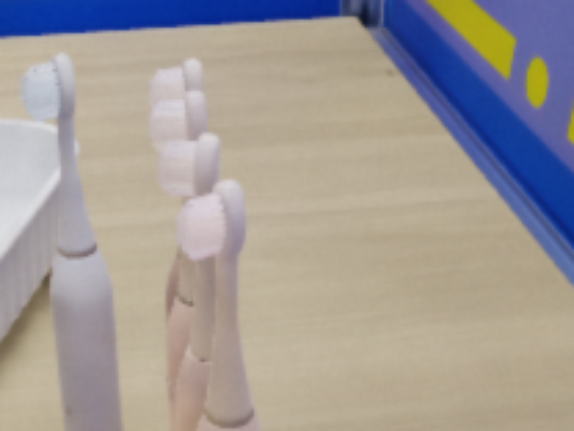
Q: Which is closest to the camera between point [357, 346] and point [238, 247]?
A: Point [238, 247] is closest.
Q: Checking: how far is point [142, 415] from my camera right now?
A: The depth is 51.1 cm.
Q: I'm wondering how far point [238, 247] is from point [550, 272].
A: About 39.8 cm, straight-line.
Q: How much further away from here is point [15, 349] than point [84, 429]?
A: I'd say 14.0 cm.
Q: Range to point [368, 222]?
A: Maybe 68.5 cm.
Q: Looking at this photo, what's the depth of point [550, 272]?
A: 63.8 cm, roughly.
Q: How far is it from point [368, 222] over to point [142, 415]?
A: roughly 23.2 cm
